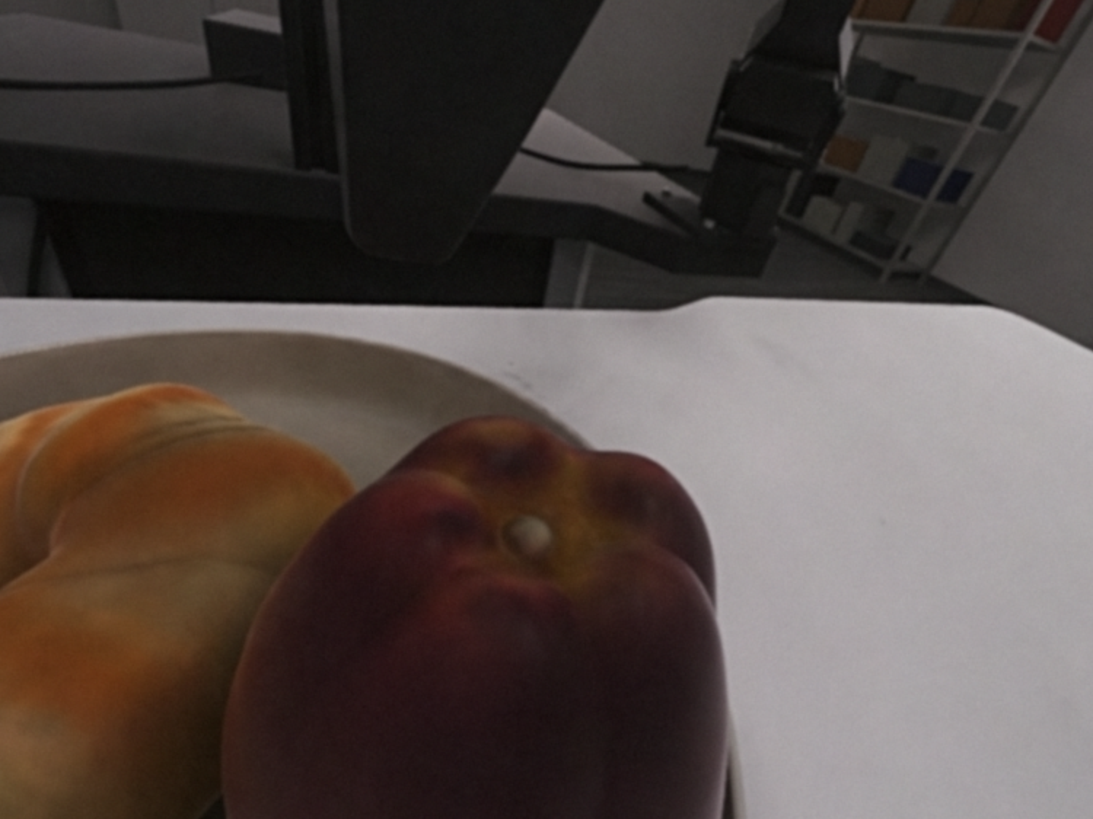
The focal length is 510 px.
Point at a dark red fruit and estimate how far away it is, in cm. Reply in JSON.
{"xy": [459, 601], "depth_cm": 4.8}
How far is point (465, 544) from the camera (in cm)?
5.4
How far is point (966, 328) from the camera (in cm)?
42.8
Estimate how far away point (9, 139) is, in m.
0.291
